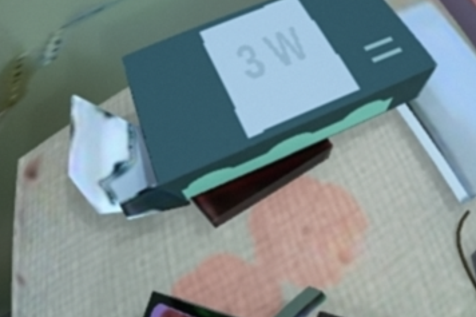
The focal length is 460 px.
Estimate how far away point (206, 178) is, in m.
0.16
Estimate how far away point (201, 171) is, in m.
0.15
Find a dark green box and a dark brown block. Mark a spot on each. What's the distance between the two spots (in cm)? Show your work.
Dark green box: pixel (229, 111), depth ≈ 15.0 cm
Dark brown block: pixel (274, 173), depth ≈ 16.8 cm
Gap across the image ≈ 2.7 cm
Depth gap = 16.8 - 15.0 = 1.8 cm
Total distance = sqrt(gap across the image^2 + depth gap^2) = sqrt(2.7^2 + 1.8^2) = 3.2 cm
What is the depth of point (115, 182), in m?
0.16
